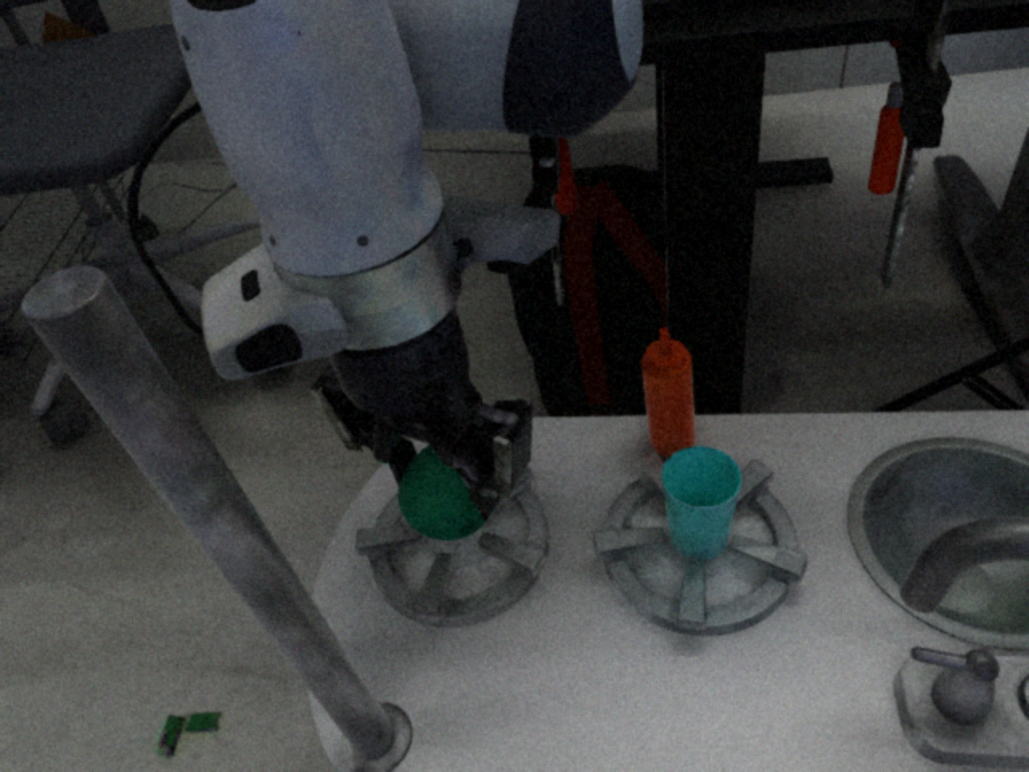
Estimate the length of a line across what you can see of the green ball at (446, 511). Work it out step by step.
Real size ~ 6.0 cm
Edge pixels: (405, 471), (470, 534)
Size in pixels = sqrt((470 - 405)**2 + (534 - 471)**2) = 91 px
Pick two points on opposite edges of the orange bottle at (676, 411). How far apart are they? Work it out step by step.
Real size ~ 3.5 cm
Edge pixels: (646, 413), (694, 410)
Size in pixels = sqrt((694 - 646)**2 + (413 - 410)**2) = 48 px
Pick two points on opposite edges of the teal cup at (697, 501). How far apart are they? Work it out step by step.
Real size ~ 4.3 cm
Edge pixels: (664, 496), (734, 508)
Size in pixels = sqrt((734 - 664)**2 + (508 - 496)**2) = 71 px
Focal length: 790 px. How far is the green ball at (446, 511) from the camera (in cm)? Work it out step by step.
Depth = focal length * real size / size in pixels = 790 * 6.0 / 91 = 52.1 cm
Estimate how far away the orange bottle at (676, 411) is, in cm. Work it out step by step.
Depth = focal length * real size / size in pixels = 790 * 3.5 / 48 = 57.6 cm
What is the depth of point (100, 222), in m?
1.406
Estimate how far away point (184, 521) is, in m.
0.304
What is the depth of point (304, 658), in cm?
38.4
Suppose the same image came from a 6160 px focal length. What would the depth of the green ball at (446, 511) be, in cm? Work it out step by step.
Depth = focal length * real size / size in pixels = 6160 * 6.0 / 91 = 406.2 cm
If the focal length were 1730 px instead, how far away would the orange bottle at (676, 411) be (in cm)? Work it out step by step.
Depth = focal length * real size / size in pixels = 1730 * 3.5 / 48 = 126.1 cm
